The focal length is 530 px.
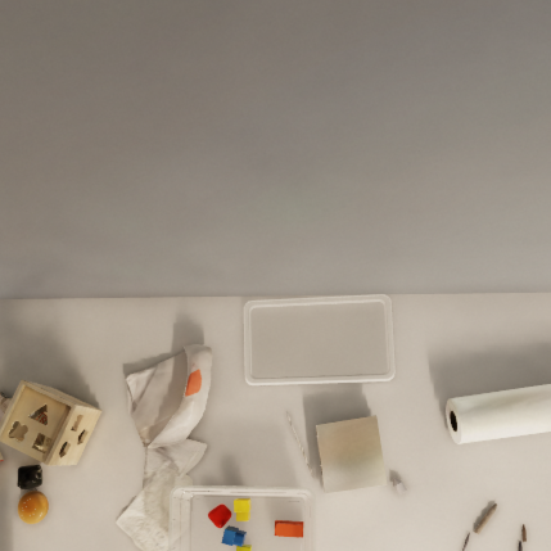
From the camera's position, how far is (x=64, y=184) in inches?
30.66

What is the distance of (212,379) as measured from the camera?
3.961 feet

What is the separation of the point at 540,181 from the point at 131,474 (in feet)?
3.178

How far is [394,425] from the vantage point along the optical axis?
115.3 centimetres

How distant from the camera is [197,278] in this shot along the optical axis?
1.151 meters

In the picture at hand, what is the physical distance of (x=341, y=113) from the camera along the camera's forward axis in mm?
642

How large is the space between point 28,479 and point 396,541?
2.728 ft

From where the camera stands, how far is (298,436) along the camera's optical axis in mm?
1153

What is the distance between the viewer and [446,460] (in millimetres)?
1122

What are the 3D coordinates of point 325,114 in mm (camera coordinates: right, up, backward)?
(52, 162, -643)

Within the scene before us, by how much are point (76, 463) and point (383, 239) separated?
835mm

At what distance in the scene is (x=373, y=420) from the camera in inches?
43.32

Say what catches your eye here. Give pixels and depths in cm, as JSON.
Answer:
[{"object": "white cloth", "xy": [157, 474], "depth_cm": 113.3}, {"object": "small carton", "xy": [348, 439], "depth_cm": 108.9}, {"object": "clear tub lid", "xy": [301, 342], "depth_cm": 122.4}, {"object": "wooden shape sorter box", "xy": [63, 411], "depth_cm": 106.7}, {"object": "paper towel roll", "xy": [545, 406], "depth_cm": 106.1}]

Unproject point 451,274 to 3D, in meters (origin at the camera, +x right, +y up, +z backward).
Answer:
(0.355, -0.019, -1.129)
